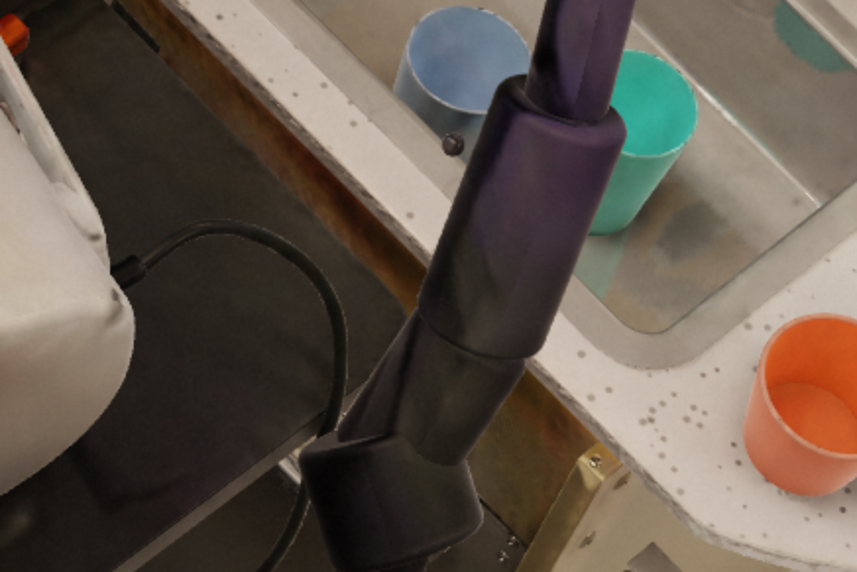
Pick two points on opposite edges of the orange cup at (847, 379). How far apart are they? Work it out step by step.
Actual span ≈ 6.0 cm
Edge pixels: (838, 489), (853, 318)
Apparent span = sqrt((853 - 838)^2 + (489 - 318)^2) = 172 px
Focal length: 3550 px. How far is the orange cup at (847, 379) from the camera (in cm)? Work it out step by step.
Distance from the camera = focal length * actual span / apparent span = 3550 * 6.0 / 172 = 123.8 cm
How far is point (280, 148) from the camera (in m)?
1.306
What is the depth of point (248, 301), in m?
1.076
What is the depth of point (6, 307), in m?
0.871
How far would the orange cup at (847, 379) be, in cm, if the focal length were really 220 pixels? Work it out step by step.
Distance from the camera = focal length * actual span / apparent span = 220 * 6.0 / 172 = 7.7 cm
